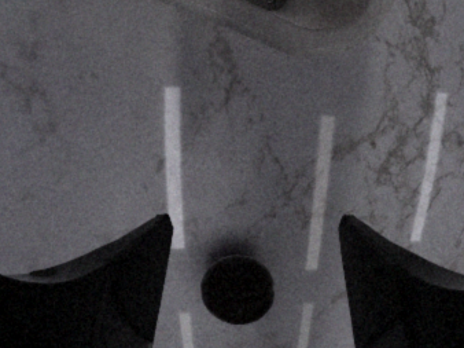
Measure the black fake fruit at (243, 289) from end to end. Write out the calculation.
Actual span ≈ 5.6 cm
Edges: (200, 289), (274, 289)
Span in the image = 274 - 200 = 74 px
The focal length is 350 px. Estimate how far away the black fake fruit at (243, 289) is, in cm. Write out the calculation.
Depth = focal length · actual span / span in the image = 350 · 5.6 / 74 = 26.5 cm
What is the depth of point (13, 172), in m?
0.23
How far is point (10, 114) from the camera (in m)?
0.21
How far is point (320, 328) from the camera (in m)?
0.34
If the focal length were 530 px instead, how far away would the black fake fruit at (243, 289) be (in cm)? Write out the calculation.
Depth = focal length · actual span / span in the image = 530 · 5.6 / 74 = 40.1 cm
